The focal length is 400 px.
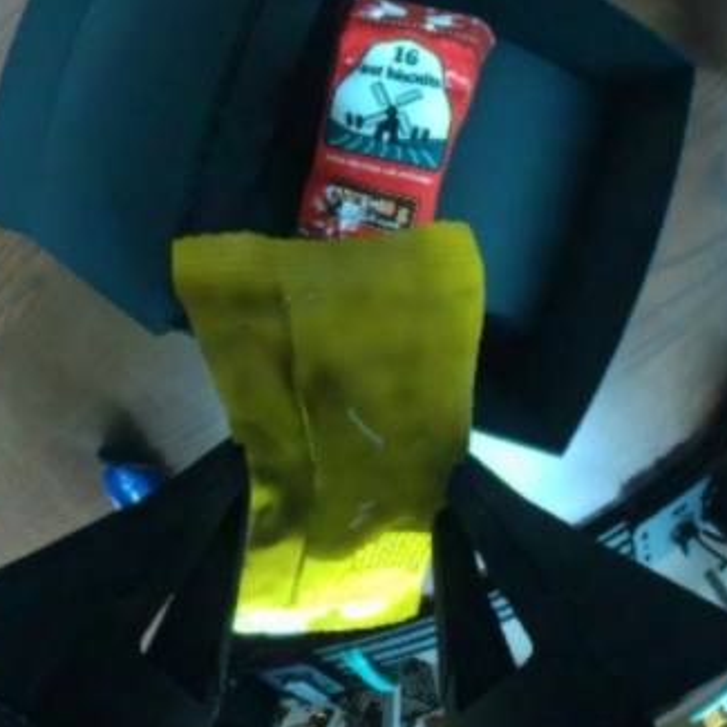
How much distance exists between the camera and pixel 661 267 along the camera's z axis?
21.1 centimetres

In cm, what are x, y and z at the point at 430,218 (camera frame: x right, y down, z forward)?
(2.8, -5.9, 15.5)

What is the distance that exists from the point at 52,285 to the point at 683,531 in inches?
20.27

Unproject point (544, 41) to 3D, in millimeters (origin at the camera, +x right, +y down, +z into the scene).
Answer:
(100, -165, 149)

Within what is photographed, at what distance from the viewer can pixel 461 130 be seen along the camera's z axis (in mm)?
185

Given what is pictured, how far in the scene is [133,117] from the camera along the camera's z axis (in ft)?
0.438

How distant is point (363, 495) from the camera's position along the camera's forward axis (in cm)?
7.8

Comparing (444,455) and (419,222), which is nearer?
(444,455)

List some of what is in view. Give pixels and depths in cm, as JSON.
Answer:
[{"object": "yellow snack wrapper", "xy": [320, 439], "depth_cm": 7.3}, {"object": "red biscuit packet", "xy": [426, 65], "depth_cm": 13.4}]

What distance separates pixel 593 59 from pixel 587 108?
0.035 meters

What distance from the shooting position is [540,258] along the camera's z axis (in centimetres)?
20.8

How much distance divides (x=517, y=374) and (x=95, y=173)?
0.255 m

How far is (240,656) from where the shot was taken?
13.75 inches

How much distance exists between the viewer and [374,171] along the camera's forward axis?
0.500ft

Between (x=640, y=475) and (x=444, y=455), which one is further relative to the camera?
(x=640, y=475)

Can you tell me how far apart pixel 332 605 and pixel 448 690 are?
5.4cm

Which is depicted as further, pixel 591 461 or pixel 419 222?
pixel 591 461

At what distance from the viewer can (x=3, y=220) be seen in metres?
0.197
